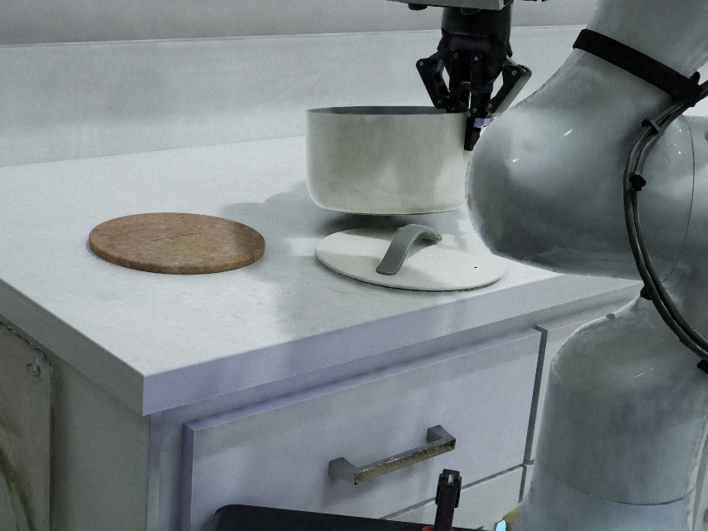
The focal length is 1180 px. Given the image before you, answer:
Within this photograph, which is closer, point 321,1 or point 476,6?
point 476,6

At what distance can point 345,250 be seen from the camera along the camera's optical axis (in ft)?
4.127

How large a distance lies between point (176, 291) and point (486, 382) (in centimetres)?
35.6

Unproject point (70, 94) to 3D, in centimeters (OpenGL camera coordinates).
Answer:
(-36.6, 22.1, -152.8)

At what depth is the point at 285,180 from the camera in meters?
1.543

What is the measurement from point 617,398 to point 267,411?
0.395 m

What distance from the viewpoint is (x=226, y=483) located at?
1054 millimetres

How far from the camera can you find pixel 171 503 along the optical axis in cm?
104.2

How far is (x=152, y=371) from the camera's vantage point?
942mm

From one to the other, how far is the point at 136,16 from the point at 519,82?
0.581 metres

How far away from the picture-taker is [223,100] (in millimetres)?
1691

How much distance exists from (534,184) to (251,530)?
1.522 feet

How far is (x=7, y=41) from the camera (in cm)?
146.7

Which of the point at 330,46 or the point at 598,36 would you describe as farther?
the point at 330,46

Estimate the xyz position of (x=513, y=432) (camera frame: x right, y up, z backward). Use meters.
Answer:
(0.178, -0.186, -1.322)

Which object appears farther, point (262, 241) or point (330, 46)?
point (330, 46)

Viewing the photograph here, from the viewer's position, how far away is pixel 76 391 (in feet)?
3.580
